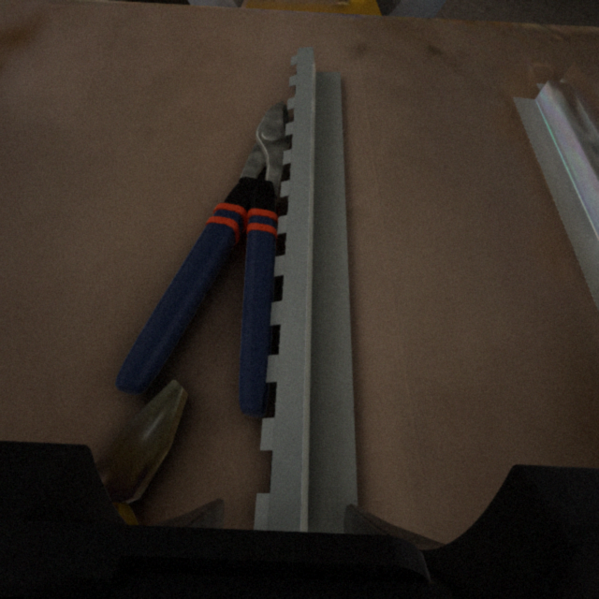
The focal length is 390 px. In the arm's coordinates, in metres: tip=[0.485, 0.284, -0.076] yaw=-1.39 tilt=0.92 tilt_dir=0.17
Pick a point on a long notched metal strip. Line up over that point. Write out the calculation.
Long notched metal strip: pixel (314, 216)
Spot straight below the gripper: (283, 512)
Offset right in the picture ~ 0.011 m
Offset up in the picture ~ 0.179 m
Picture right, in the arm's axes = (cos(yaw), sin(yaw)) = (cos(-1.39), sin(-1.39)) = (0.180, -0.984)
Picture up, in the arm's axes = (-sin(yaw), cos(yaw)) = (0.984, 0.180)
Move = offset right * picture right + offset up * picture up = 0.011 * (0.180, -0.984) + 0.179 * (0.984, 0.180) = (0.178, 0.021) m
Target = tip + move = (0.485, 0.284) + (0.178, 0.021) = (0.663, 0.305) m
Length of the move = sqrt(0.178**2 + 0.021**2) = 0.179 m
Lined up already (within 0.02 m)? 0.179 >= 0.02, so no
